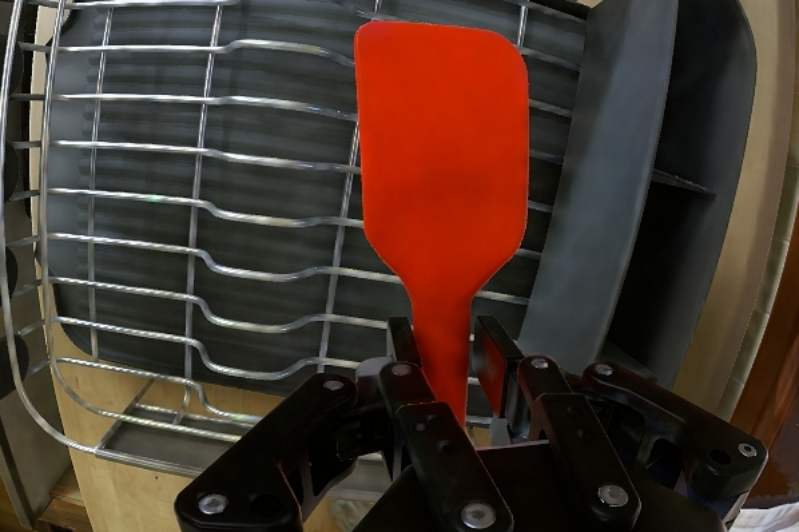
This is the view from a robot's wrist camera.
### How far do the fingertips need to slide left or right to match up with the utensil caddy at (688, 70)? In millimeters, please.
145 right

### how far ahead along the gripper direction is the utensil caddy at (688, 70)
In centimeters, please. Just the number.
6.0

